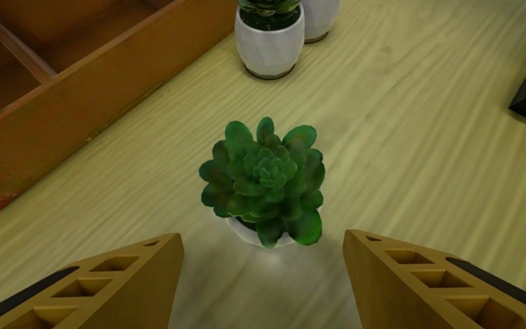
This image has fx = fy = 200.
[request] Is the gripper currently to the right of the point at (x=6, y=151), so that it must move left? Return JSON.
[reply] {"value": true}
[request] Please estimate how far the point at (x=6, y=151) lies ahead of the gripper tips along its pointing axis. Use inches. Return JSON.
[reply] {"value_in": 2.1}
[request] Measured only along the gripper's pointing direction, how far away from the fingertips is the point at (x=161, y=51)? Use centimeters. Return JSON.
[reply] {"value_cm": 12.5}
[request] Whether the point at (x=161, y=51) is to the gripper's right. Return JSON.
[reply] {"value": false}
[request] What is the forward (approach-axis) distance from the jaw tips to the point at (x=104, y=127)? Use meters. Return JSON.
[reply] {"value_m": 0.099}
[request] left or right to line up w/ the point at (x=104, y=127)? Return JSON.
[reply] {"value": "left"}
